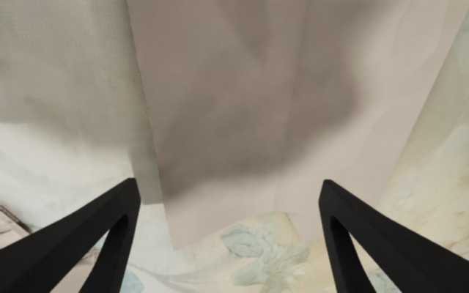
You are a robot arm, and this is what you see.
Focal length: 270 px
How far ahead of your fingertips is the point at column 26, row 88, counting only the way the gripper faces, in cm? About 3.2cm
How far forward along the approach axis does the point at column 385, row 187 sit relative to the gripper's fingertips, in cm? About 4.8cm
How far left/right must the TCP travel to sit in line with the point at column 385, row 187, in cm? Right: 10.3cm
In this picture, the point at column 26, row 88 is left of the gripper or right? Left
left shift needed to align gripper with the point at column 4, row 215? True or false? True
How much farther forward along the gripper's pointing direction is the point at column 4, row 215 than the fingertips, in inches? About 0.9in
